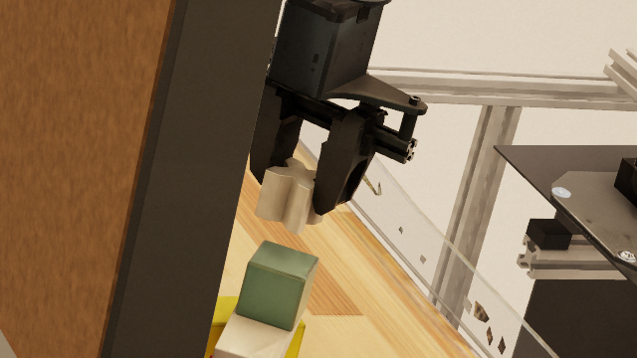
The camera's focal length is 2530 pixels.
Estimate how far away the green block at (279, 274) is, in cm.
124.9
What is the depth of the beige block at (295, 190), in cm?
117.8
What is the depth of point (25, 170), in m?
1.206
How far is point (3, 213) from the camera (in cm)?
123.1
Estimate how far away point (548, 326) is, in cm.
173.2
